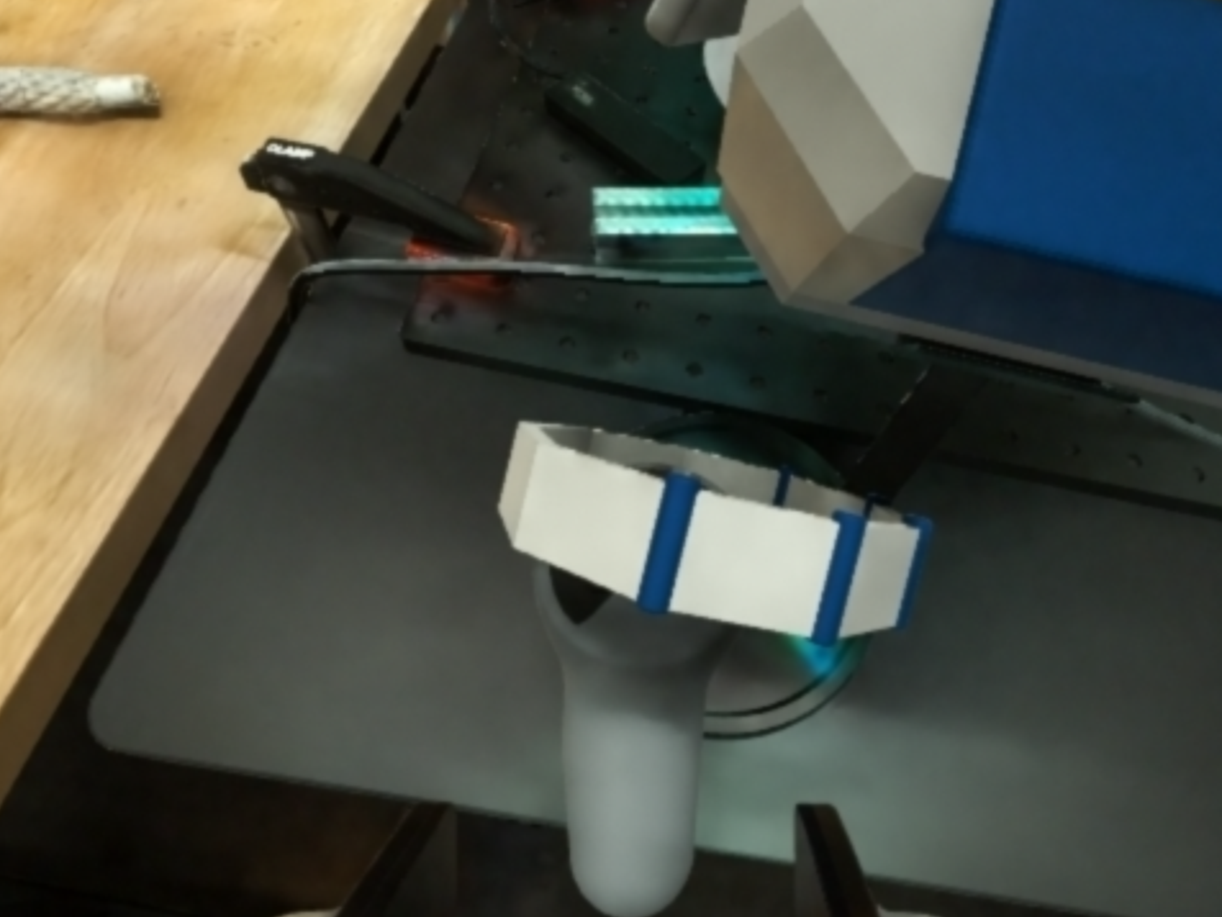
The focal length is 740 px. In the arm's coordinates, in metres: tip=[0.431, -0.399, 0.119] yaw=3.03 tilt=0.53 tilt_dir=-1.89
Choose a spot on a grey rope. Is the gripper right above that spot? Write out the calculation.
Grey rope: pixel (70, 93)
Spot straight below the gripper: (621, 834)
Gap right in the image ≈ -0.255 m
Gap up in the image ≈ 0.290 m
Image right, in the arm's axes = (cos(yaw), sin(yaw)) = (cos(3.03), sin(3.03)) = (-0.994, 0.111)
Image up, in the arm's axes = (-sin(yaw), cos(yaw)) = (-0.111, -0.994)
Move = gap right × image right + gap up × image up = -0.255 × (-0.994, 0.111) + 0.290 × (-0.111, -0.994) = (0.221, -0.317) m
New position = tip + move = (0.431, -0.399) + (0.221, -0.317) = (0.652, -0.716) m
Distance to move = √(0.221² + (-0.317)²) = 0.386 m
Lined up (within 0.02 m)? 0.386 ≥ 0.02, so no
